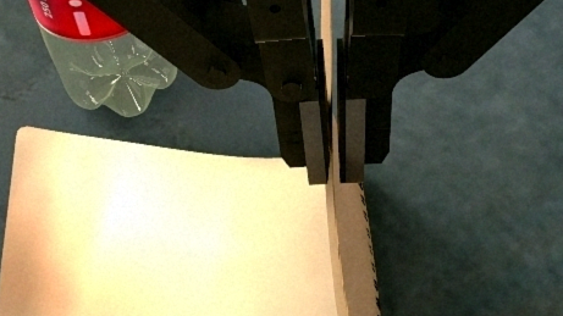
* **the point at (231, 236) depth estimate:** 41.3 cm
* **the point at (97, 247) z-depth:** 39.8 cm
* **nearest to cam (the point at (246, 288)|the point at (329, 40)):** the point at (329, 40)
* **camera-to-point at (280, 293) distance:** 39.8 cm
